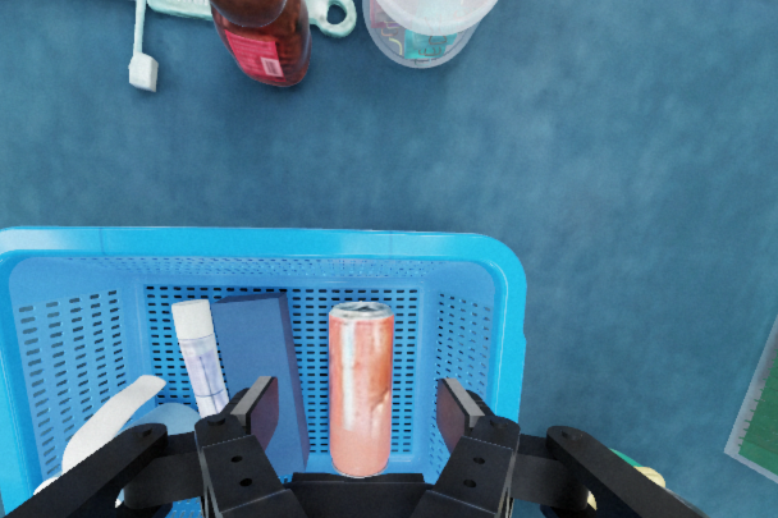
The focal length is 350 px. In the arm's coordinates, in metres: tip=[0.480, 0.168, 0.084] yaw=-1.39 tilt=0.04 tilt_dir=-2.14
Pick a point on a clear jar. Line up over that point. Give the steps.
Clear jar: at (401, 39)
Spot straight below the gripper: (352, 326)
Offset right in the picture ~ 0.033 m
Offset up in the picture ~ 0.214 m
Picture right, in the arm's axes = (cos(yaw), sin(yaw)) = (cos(-1.39), sin(-1.39)) = (0.180, -0.984)
Picture up, in the arm's axes = (-sin(yaw), cos(yaw)) = (0.984, 0.180)
Move = offset right * picture right + offset up * picture up = 0.033 * (0.180, -0.984) + 0.214 * (0.984, 0.180) = (0.217, 0.006) m
New position = tip + move = (0.480, 0.168) + (0.217, 0.006) = (0.697, 0.174) m
Length of the move = sqrt(0.217**2 + 0.006**2) = 0.217 m
Lined up before the move (within 0.02 m)? 0.217 >= 0.02, so no
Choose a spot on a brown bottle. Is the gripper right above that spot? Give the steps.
Brown bottle: at (270, 33)
Spot straight below the gripper: (352, 326)
Offset right in the picture ~ -0.055 m
Offset up in the picture ~ 0.196 m
Picture right, in the arm's axes = (cos(yaw), sin(yaw)) = (cos(-1.39), sin(-1.39)) = (0.180, -0.984)
Picture up, in the arm's axes = (-sin(yaw), cos(yaw)) = (0.984, 0.180)
Move = offset right * picture right + offset up * picture up = -0.055 * (0.180, -0.984) + 0.196 * (0.984, 0.180) = (0.183, 0.089) m
New position = tip + move = (0.480, 0.168) + (0.183, 0.089) = (0.663, 0.257) m
Length of the move = sqrt(0.183**2 + 0.089**2) = 0.203 m
Lined up (within 0.02 m)? 0.203 >= 0.02, so no
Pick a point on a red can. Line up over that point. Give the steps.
Red can: at (367, 427)
Spot straight below the gripper: (352, 326)
Offset right in the picture ~ 0.013 m
Offset up in the picture ~ -0.086 m
Picture right, in the arm's axes = (cos(yaw), sin(yaw)) = (cos(-1.39), sin(-1.39)) = (0.180, -0.984)
Picture up, in the arm's axes = (-sin(yaw), cos(yaw)) = (0.984, 0.180)
Move = offset right * picture right + offset up * picture up = 0.013 * (0.180, -0.984) + (-0.086) * (0.984, 0.180) = (-0.082, -0.028) m
New position = tip + move = (0.480, 0.168) + (-0.082, -0.028) = (0.398, 0.140) m
Length of the move = sqrt((-0.082)**2 + (-0.028)**2) = 0.087 m
Lined up before the move (within 0.02 m)? 0.087 >= 0.02, so no
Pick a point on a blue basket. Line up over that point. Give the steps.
Blue basket: at (266, 264)
Spot straight below the gripper: (352, 326)
Offset right in the picture ~ -0.063 m
Offset up in the picture ~ 0.049 m
Picture right, in the arm's axes = (cos(yaw), sin(yaw)) = (cos(-1.39), sin(-1.39)) = (0.180, -0.984)
Picture up, in the arm's axes = (-sin(yaw), cos(yaw)) = (0.984, 0.180)
Move = offset right * picture right + offset up * picture up = -0.063 * (0.180, -0.984) + 0.049 * (0.984, 0.180) = (0.037, 0.071) m
New position = tip + move = (0.480, 0.168) + (0.037, 0.071) = (0.517, 0.239) m
Length of the move = sqrt(0.037**2 + 0.071**2) = 0.080 m
Lined up before the move (within 0.02 m)? 0.080 >= 0.02, so no
